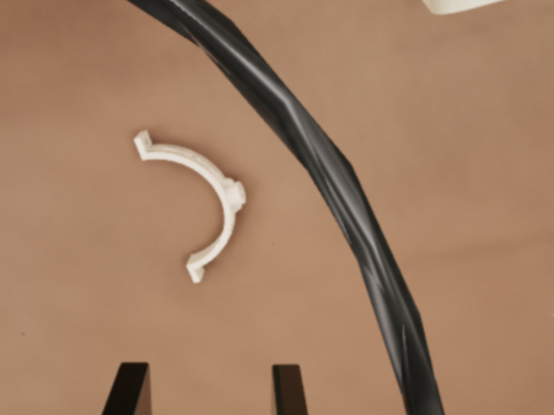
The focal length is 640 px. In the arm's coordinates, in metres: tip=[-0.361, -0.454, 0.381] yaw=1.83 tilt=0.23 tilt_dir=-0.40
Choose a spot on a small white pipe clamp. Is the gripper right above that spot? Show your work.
Small white pipe clamp: at (177, 154)
Spot straight below the gripper: (304, 54)
Gap right in the image ≈ -0.104 m
Gap up in the image ≈ -0.084 m
Image right, in the arm's axes = (cos(yaw), sin(yaw)) = (cos(1.83), sin(1.83)) = (-0.256, 0.967)
Image up, in the arm's axes = (-sin(yaw), cos(yaw)) = (-0.967, -0.256)
Move = gap right × image right + gap up × image up = -0.104 × (-0.256, 0.967) + (-0.084) × (-0.967, -0.256) = (0.108, -0.079) m
New position = tip + move = (-0.361, -0.454) + (0.108, -0.079) = (-0.253, -0.533) m
Length of the move = √(0.108² + (-0.079)²) = 0.134 m
Lined up (within 0.02 m)? 0.134 ≥ 0.02, so no
